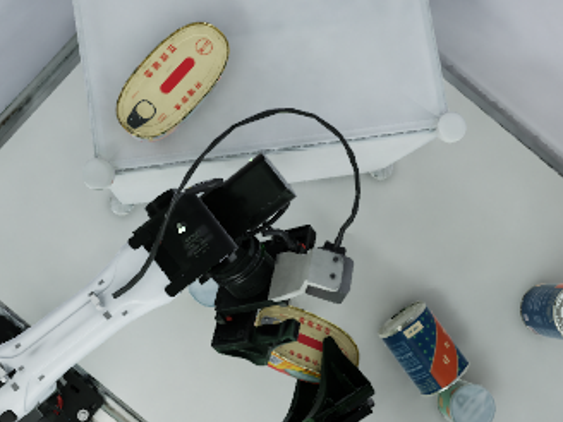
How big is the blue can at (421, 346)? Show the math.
Real size ≈ 13.5 cm
Opposite edges: (396, 313), (451, 385)
Size in pixels = √((451 − 396)² + (385 − 313)²) = 91 px
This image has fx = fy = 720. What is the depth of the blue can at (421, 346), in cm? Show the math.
Depth = focal length × real size / size in pixels = 720 × 13.5 / 91 = 106.8 cm
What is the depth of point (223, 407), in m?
1.069
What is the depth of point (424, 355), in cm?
102.9
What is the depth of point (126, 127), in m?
0.755
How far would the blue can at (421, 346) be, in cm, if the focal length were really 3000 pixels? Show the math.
Depth = focal length × real size / size in pixels = 3000 × 13.5 / 91 = 445.1 cm
